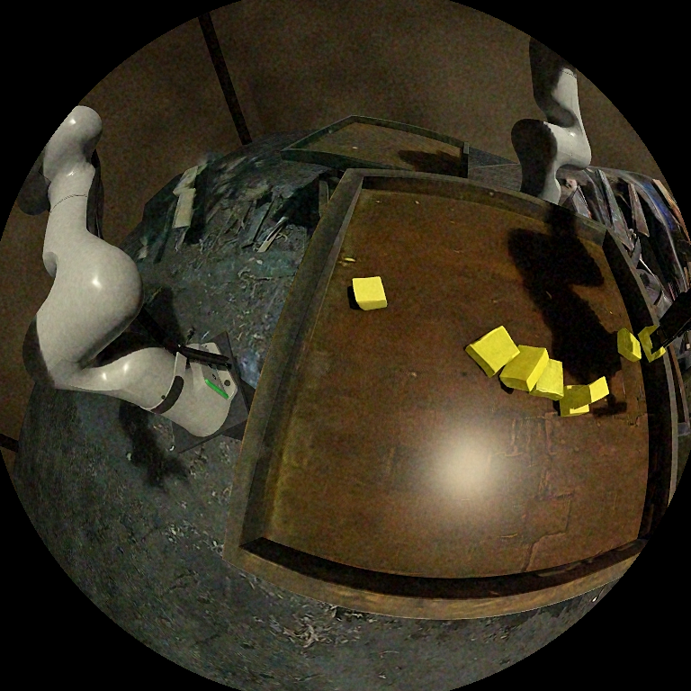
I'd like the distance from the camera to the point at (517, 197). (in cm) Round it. Approximately 33 cm.
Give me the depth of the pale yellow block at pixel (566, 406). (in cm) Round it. Approximately 20 cm.
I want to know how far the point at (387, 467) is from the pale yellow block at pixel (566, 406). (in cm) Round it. Approximately 22 cm.
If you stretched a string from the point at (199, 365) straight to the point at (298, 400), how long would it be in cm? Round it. Approximately 28 cm.
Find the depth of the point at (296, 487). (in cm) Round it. Approximately 22 cm.
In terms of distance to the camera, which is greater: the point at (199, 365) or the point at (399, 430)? The point at (199, 365).
